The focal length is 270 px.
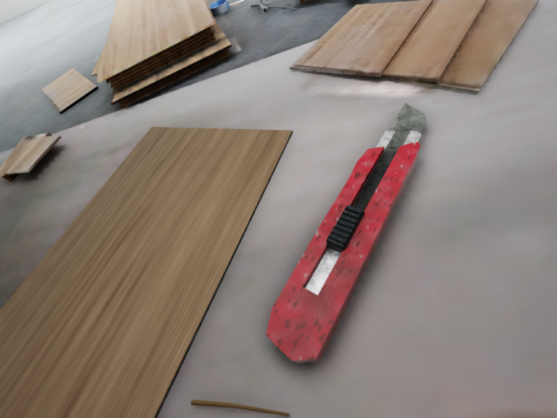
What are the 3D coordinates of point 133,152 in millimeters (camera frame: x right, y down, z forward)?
(-137, -54, 250)

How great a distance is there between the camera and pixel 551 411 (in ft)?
0.283

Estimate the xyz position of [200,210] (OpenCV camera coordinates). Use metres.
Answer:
(-0.053, 0.001, 0.180)

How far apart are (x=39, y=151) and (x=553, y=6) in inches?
18.99

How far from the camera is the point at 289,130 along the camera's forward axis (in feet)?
0.657

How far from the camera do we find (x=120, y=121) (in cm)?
30.0

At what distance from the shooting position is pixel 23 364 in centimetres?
15.3

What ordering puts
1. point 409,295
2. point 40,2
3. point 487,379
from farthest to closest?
point 40,2
point 409,295
point 487,379

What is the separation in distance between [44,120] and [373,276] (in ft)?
1.577

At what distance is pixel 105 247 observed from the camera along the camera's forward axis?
187 millimetres

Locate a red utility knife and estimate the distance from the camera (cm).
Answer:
(306, 298), 11.9 cm

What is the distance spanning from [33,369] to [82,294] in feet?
0.141

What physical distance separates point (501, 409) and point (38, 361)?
222mm

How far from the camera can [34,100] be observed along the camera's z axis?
1.454ft

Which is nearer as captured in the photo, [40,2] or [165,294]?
[165,294]

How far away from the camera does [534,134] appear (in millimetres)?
143

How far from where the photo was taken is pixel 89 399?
130 millimetres

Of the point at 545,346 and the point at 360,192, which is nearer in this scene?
the point at 545,346
